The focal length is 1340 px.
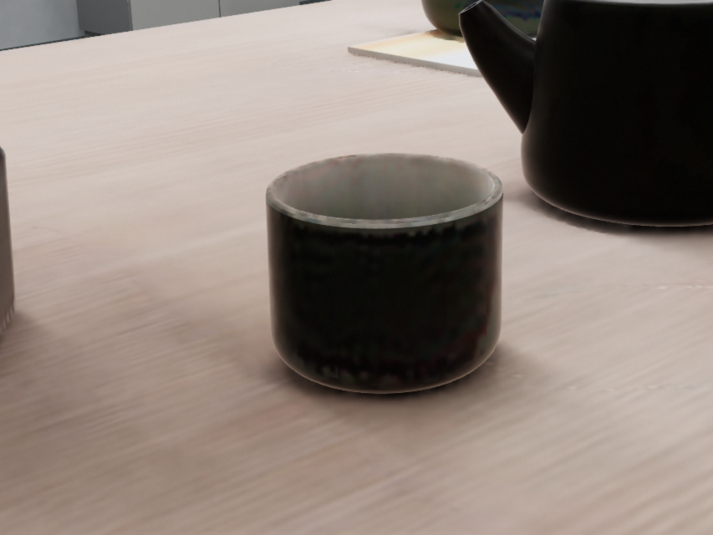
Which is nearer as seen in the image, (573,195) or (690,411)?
(690,411)

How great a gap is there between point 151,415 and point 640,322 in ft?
0.428

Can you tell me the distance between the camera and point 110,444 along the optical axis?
0.295 metres

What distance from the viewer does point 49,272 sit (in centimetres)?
40.1

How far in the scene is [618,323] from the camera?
0.351 m

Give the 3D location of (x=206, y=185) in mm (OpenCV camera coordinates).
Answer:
(-54, -29, 482)

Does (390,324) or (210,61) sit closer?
(390,324)

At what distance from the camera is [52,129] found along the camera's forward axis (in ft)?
1.866

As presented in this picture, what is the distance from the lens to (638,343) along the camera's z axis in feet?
1.109

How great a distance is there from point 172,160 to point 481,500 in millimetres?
281

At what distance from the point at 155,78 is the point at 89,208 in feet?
0.694

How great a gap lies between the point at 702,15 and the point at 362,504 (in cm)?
20.6

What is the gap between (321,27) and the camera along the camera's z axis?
0.783 m

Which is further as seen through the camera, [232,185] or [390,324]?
[232,185]

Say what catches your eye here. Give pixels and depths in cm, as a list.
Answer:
- black teapot [599, 111]: 41.2 cm
- dark cup [354, 308]: 30.2 cm

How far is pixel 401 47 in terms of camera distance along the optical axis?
69.7cm

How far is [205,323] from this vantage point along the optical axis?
35.9 cm

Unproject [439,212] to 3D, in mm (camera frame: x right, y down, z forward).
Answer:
(21, -14, 346)
